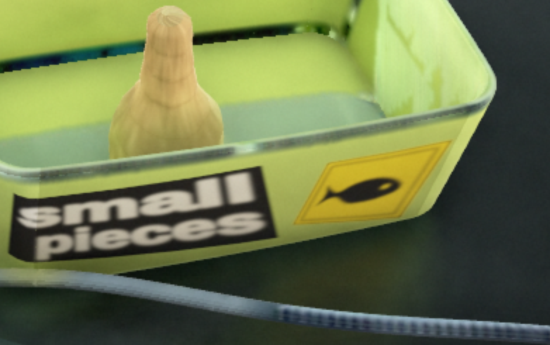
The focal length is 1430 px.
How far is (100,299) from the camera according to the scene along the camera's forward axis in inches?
11.36

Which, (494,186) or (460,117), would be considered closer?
(460,117)

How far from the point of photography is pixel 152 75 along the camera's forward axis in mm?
274

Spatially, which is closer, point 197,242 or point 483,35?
point 197,242

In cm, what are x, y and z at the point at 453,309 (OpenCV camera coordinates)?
(3.7, 2.9, 30.2)

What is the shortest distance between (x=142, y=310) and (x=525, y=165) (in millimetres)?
101

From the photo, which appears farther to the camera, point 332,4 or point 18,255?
point 332,4

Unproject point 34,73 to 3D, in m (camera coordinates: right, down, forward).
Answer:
(-0.055, -0.022, 0.324)

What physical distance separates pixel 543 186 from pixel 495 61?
41 mm

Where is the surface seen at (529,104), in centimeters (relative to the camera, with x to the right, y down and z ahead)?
(6.2, -1.6, 34.8)

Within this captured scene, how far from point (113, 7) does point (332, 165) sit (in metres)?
0.071

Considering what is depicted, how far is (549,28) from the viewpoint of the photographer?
0.369 metres

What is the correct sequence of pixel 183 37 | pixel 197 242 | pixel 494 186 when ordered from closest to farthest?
pixel 183 37, pixel 197 242, pixel 494 186

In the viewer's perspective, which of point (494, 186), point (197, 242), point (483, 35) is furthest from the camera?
point (483, 35)

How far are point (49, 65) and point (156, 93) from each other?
0.191 ft

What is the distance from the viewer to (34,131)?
1.026 feet

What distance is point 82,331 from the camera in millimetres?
283

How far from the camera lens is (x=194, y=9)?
33.2cm

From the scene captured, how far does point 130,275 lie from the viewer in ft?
0.964

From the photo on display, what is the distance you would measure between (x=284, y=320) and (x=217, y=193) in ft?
0.091

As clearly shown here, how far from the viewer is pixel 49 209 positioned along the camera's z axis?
0.265m

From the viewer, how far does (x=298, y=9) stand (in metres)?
0.343

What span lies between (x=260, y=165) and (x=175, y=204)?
0.72 inches
